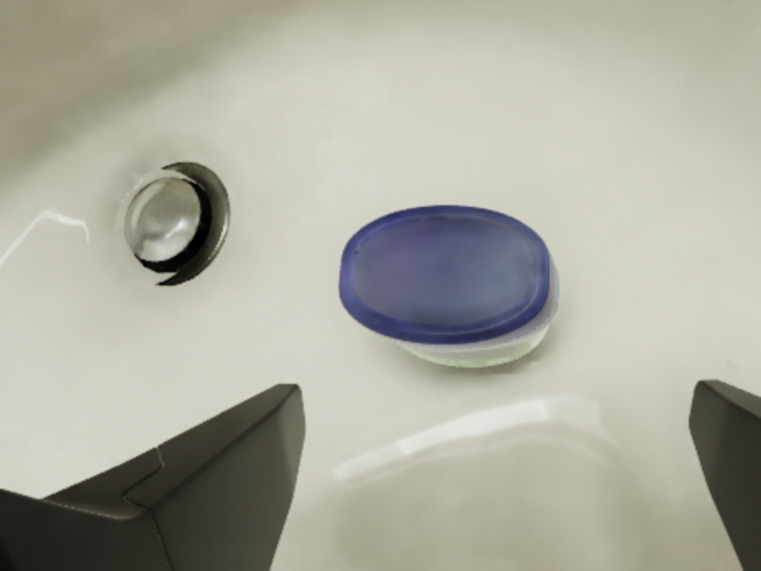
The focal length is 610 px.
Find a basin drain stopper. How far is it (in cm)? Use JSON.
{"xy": [148, 233], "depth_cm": 21.4}
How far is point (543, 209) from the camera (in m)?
0.201
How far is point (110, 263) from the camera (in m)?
0.221
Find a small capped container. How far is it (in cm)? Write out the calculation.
Position in the image: (423, 302)
Edge pixels: (338, 286), (558, 286)
Span in the image = 558 - 338 = 220 px
Physical span ≈ 5.5 cm
Distance = focal length * physical span / span in the image = 610 * 5.5 / 220 = 15.2 cm
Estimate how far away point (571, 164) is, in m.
0.196
